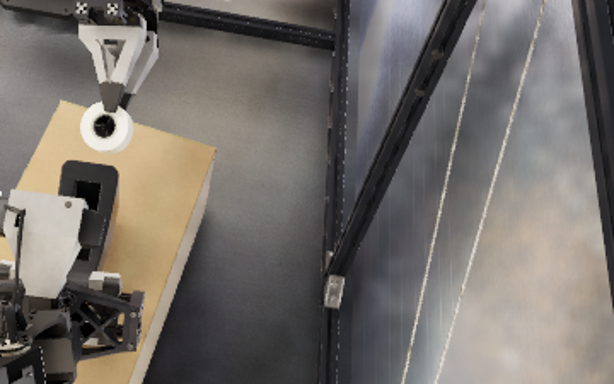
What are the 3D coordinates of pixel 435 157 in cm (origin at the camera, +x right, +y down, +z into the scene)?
(11.6, -3.0, 83.7)

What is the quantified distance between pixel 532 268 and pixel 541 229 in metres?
0.025

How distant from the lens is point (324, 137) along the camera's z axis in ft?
4.058

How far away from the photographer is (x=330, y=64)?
131.8 centimetres

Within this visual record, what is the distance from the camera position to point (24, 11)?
4.025 feet

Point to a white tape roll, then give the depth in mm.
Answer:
(96, 122), 908 mm

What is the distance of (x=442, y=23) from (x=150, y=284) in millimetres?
387

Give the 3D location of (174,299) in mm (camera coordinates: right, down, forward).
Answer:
(-156, 126, 1046)

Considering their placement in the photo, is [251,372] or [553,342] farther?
[251,372]

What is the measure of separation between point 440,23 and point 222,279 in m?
0.460

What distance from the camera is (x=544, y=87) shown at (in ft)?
1.990

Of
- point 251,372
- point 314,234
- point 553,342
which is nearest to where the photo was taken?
point 553,342

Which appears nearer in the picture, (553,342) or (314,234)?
(553,342)

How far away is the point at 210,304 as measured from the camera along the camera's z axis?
1.052 m

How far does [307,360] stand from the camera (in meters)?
1.035

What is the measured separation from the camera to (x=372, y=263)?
1.021 metres

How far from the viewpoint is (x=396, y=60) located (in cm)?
107.7

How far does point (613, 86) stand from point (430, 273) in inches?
15.59
